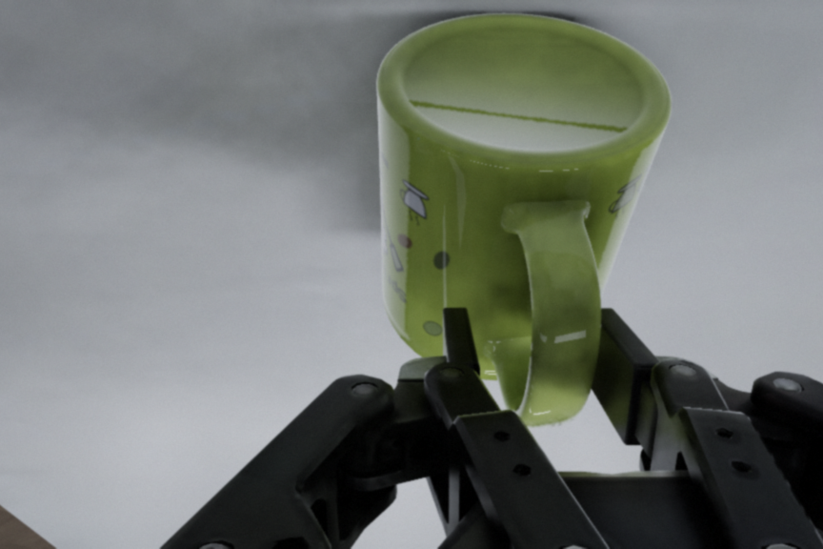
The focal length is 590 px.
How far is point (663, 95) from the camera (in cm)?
16.2
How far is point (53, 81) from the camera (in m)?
0.217
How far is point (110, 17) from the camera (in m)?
0.199
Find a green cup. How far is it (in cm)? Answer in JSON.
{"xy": [523, 137], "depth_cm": 15.2}
